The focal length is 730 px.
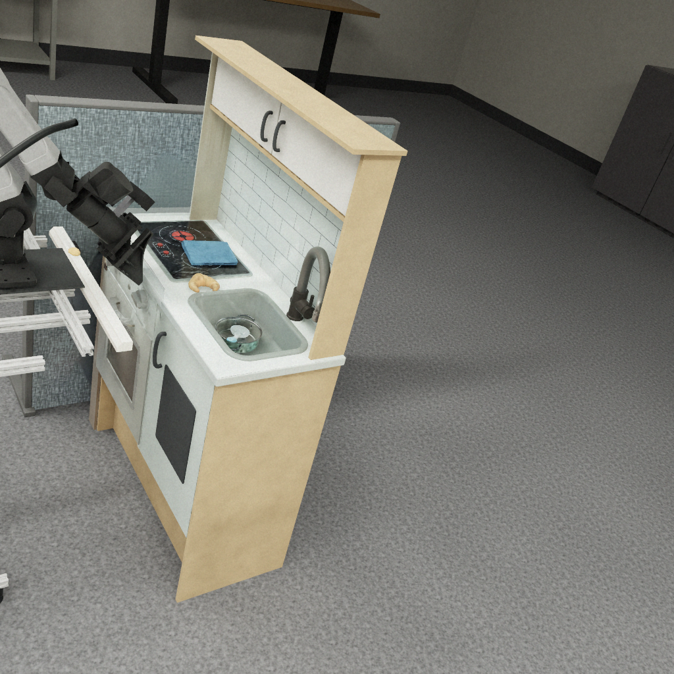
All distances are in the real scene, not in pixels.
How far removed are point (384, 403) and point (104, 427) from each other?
915 millimetres

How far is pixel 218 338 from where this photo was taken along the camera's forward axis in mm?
1403

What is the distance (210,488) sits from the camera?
4.863 ft

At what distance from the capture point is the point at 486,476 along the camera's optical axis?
2277 millimetres

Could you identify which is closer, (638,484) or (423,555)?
(423,555)

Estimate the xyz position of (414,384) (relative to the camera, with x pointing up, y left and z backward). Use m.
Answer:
(-0.170, -0.278, -2.616)

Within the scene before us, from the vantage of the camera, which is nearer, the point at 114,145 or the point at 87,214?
the point at 87,214

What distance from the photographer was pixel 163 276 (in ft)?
5.115

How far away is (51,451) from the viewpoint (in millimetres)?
1937

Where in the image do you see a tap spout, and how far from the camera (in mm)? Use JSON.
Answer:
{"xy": [311, 254], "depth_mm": 1435}

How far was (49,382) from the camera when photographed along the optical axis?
2.019 m

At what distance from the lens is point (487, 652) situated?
5.675 feet

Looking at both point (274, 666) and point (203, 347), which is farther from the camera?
point (274, 666)

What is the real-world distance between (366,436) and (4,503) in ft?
3.441

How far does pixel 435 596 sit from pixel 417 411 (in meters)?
0.761

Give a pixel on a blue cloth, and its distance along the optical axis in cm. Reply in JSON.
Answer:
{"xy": [199, 254], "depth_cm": 165.6}

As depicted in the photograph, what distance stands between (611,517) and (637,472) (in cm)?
30.3

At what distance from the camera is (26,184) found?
1.394 metres

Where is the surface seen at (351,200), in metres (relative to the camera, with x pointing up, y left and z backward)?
(0.234, -0.024, -1.254)
